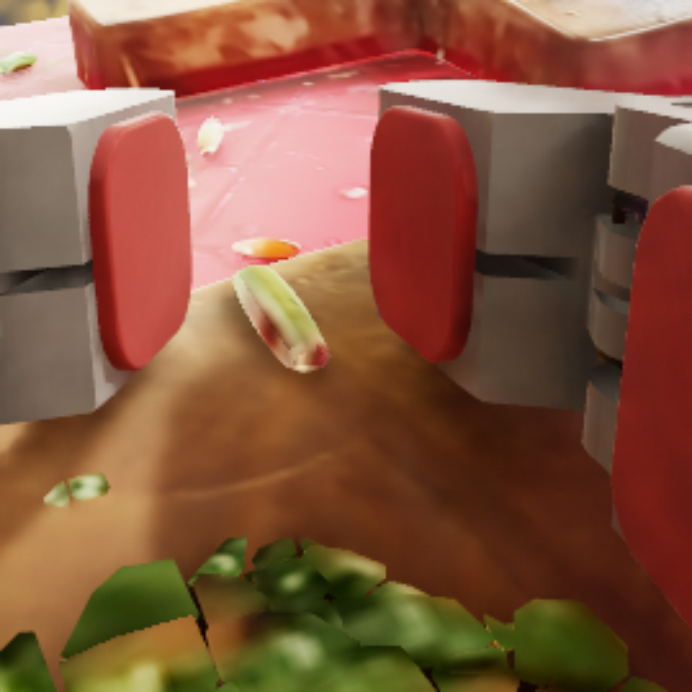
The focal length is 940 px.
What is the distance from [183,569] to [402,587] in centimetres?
2.6

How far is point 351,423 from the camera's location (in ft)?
0.441

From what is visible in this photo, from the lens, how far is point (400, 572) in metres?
0.113

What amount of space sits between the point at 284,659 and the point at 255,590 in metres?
0.011

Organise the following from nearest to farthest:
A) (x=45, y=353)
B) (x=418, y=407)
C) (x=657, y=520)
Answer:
(x=657, y=520), (x=45, y=353), (x=418, y=407)

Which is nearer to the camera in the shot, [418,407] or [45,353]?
[45,353]

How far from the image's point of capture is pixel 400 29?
1.140 ft

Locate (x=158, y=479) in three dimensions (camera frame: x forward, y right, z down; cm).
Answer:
(12.3, -2.5, 1.8)

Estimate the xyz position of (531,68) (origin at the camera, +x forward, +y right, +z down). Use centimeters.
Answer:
(30.5, 5.9, -8.9)

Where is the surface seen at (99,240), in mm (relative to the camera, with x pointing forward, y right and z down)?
(105, -28, -12)

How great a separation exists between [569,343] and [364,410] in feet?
0.121

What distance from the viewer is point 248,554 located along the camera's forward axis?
113mm

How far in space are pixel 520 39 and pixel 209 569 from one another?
0.247 metres

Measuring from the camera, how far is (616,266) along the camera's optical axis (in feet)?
0.315

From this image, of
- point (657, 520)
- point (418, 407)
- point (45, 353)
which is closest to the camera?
point (657, 520)

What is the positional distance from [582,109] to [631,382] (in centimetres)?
3.9

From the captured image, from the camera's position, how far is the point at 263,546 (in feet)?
0.364

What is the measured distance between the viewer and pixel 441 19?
33.9 cm

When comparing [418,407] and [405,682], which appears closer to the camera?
[405,682]

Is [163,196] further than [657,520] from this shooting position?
Yes

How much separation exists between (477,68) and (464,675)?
269mm

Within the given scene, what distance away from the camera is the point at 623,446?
0.080 metres

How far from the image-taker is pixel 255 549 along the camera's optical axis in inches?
4.49
